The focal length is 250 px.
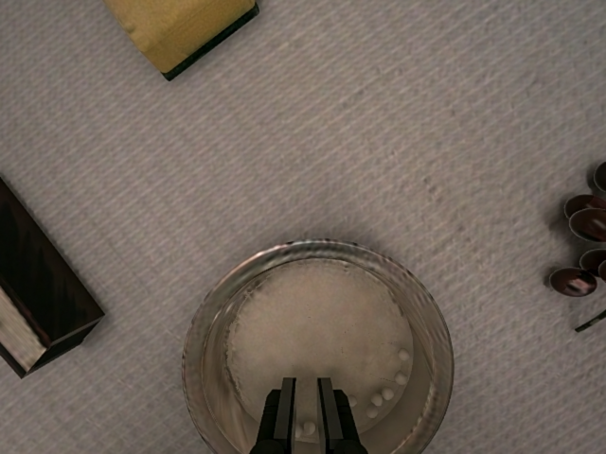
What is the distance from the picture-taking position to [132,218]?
157 millimetres

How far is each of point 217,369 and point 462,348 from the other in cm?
15.5

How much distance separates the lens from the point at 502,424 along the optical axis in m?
0.166

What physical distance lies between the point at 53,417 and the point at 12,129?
0.619 feet

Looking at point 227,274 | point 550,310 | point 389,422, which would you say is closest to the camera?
point 227,274

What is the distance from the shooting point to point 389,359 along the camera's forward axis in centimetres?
14.1

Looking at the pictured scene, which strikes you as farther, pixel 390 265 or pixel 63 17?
pixel 63 17

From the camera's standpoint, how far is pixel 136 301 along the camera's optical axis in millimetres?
160

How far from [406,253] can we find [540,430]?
0.152 m

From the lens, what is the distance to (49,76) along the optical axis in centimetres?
15.2

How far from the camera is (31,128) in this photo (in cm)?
15.3

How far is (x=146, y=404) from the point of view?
0.163m

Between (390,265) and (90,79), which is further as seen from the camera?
(90,79)

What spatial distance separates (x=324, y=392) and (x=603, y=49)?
0.853ft

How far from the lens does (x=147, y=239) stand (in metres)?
0.157

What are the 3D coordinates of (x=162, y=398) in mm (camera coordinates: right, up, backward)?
(-93, -114, -163)

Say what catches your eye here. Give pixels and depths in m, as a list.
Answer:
- whitish food (316, 344): 0.139 m
- steel bowl (208, 345): 0.126 m

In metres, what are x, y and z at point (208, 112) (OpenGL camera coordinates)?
(-0.059, 0.072, -0.153)
